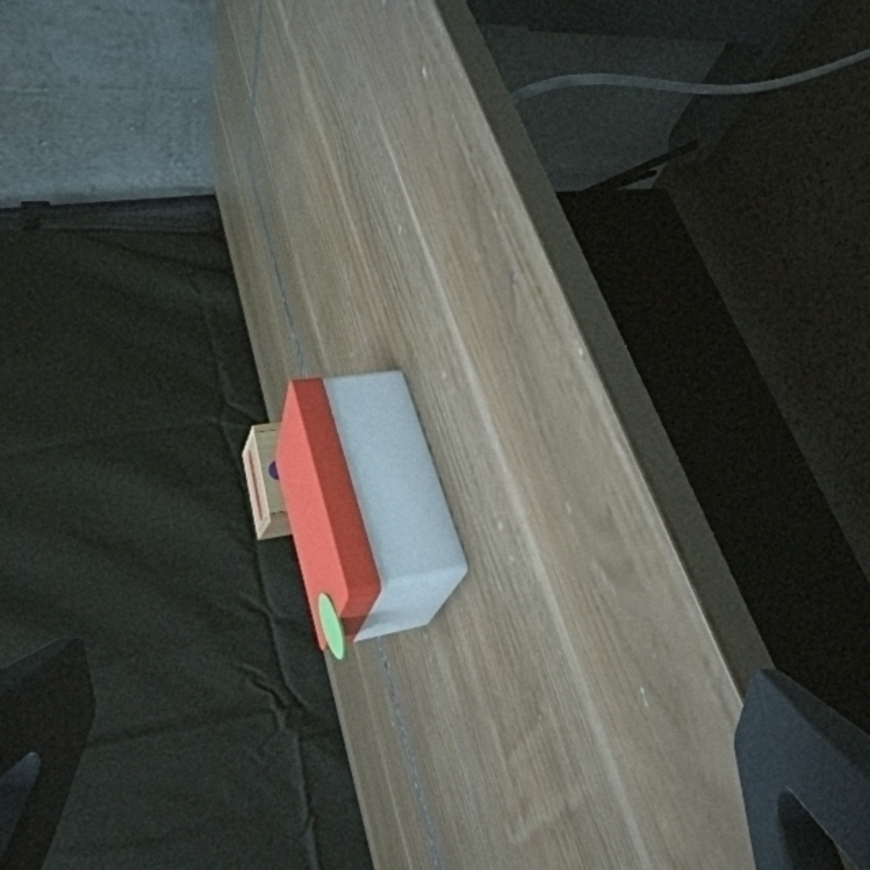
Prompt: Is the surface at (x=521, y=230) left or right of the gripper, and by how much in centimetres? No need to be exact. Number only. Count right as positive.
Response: 3

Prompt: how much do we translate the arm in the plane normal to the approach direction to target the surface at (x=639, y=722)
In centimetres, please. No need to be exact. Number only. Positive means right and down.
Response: 8, 19

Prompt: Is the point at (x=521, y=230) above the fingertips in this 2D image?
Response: yes

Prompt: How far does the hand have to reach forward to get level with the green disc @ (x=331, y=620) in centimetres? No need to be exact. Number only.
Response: 32

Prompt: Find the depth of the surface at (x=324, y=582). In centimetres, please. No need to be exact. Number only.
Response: 54

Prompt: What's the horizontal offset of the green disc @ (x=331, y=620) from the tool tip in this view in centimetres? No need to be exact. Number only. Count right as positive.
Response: -8

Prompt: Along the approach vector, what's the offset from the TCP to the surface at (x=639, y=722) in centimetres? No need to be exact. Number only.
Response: 18

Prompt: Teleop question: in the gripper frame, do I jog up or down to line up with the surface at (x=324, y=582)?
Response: down

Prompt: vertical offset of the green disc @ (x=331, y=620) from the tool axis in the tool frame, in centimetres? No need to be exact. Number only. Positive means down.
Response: 27

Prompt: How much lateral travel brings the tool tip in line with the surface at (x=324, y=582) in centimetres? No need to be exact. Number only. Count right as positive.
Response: -9

